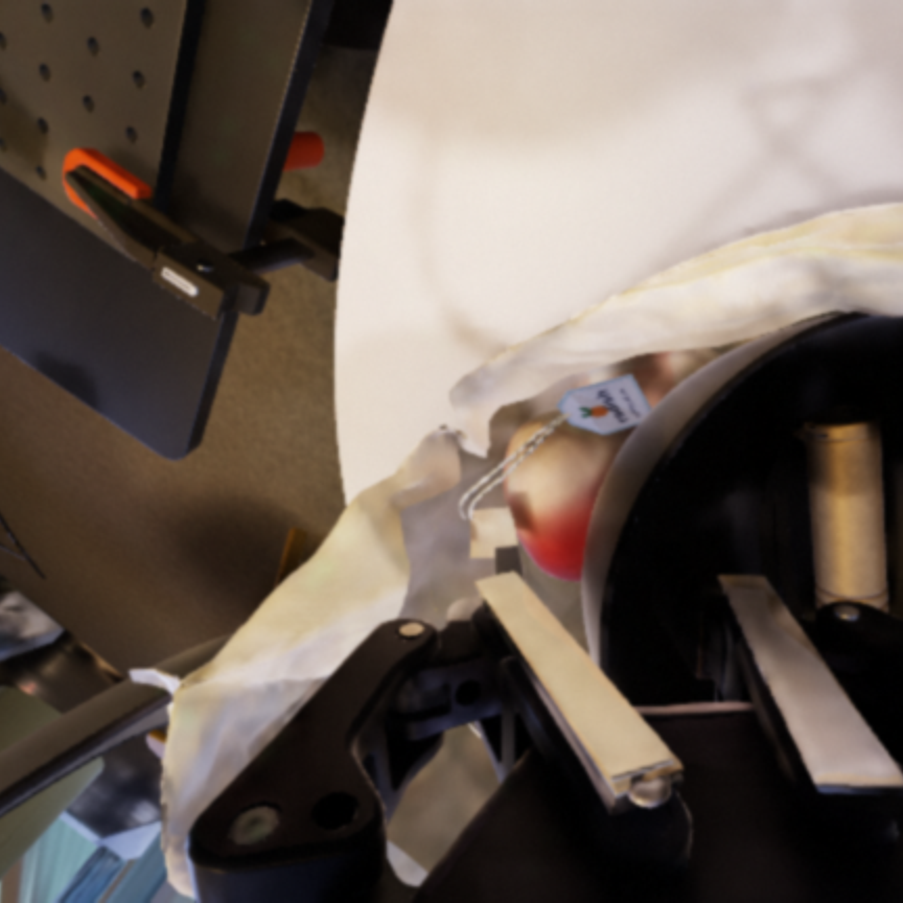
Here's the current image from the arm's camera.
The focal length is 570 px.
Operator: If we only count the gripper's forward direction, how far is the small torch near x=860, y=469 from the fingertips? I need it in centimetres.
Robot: 3.0 centimetres
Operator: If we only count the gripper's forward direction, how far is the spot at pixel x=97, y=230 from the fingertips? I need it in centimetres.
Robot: 18.3 centimetres
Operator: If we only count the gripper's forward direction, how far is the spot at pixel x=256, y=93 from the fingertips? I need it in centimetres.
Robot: 13.6 centimetres
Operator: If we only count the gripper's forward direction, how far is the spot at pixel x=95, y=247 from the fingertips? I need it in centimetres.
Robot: 20.6 centimetres
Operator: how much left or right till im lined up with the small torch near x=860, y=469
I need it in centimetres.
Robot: right by 10.2 centimetres
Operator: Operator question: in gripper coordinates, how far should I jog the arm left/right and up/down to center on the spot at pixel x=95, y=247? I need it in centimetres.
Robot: left by 25.5 centimetres and up by 11.7 centimetres
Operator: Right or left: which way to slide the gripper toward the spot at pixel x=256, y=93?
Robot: left
